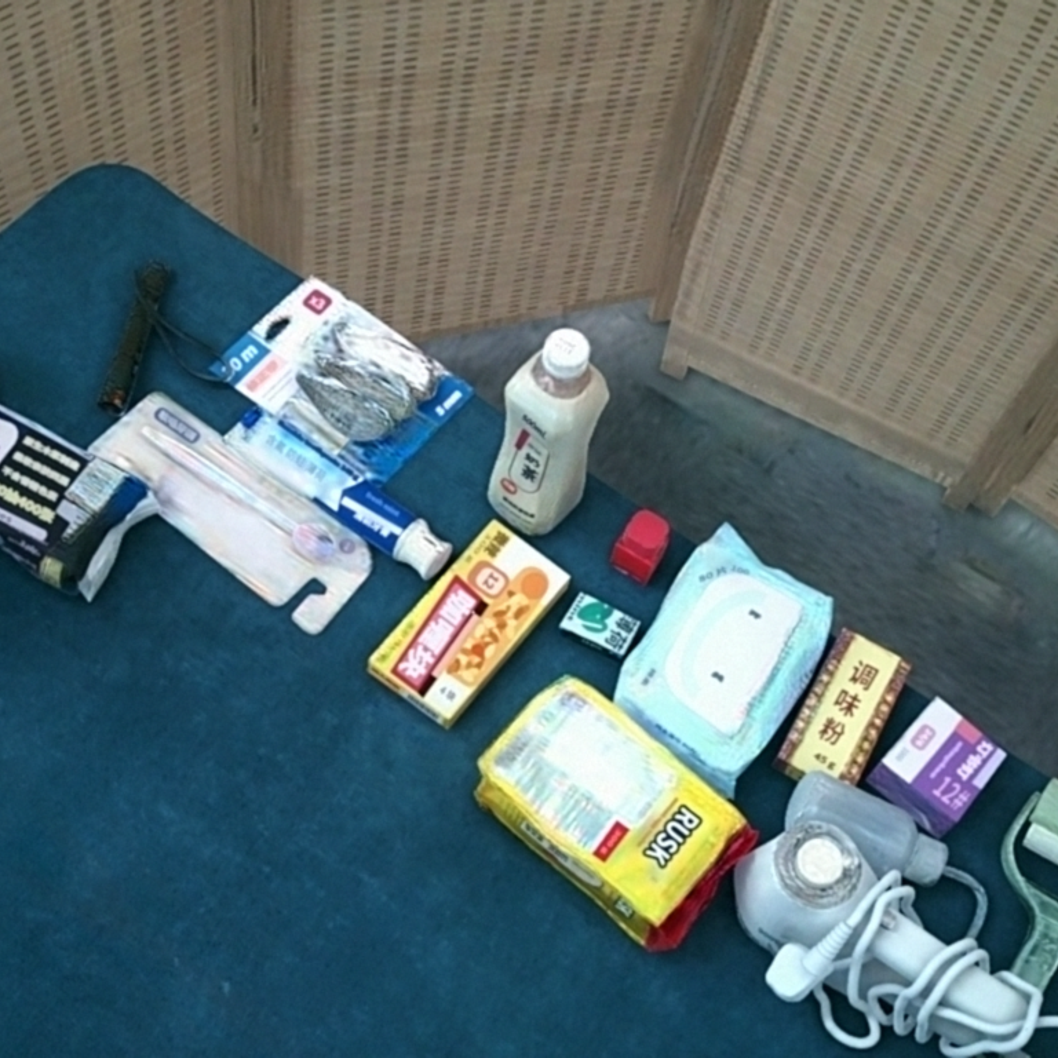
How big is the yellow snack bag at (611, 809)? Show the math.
True span: about 17.9 cm
Opposite edges: (509, 723), (712, 896)
Span in pixels = sqrt((712 - 509)^2 + (896 - 723)^2) = 267 px
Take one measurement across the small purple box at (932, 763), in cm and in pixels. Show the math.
True span: about 6.5 cm
Opposite edges: (901, 738), (974, 798)
Span in pixels = sqrt((974 - 901)^2 + (798 - 738)^2) = 94 px
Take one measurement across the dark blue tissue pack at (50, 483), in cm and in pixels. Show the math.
True span: about 9.4 cm
Opposite edges: (10, 553), (73, 444)
Span in pixels = sqrt((73 - 10)^2 + (553 - 444)^2) = 126 px
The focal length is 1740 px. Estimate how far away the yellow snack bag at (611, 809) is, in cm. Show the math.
Distance from the camera = focal length * true span / span in pixels = 1740 * 17.9 / 267 = 116.7 cm
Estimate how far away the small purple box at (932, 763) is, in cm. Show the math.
Distance from the camera = focal length * true span / span in pixels = 1740 * 6.5 / 94 = 120.3 cm
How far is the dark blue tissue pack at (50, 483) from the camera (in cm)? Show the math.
Distance from the camera = focal length * true span / span in pixels = 1740 * 9.4 / 126 = 129.8 cm
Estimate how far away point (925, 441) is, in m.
2.21
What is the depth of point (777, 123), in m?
1.86
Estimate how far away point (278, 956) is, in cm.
119.5
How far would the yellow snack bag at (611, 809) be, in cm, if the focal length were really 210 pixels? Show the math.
Distance from the camera = focal length * true span / span in pixels = 210 * 17.9 / 267 = 14.1 cm
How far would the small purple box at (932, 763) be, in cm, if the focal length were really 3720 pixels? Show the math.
Distance from the camera = focal length * true span / span in pixels = 3720 * 6.5 / 94 = 257.2 cm
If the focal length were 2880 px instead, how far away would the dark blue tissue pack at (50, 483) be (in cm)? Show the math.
Distance from the camera = focal length * true span / span in pixels = 2880 * 9.4 / 126 = 214.9 cm
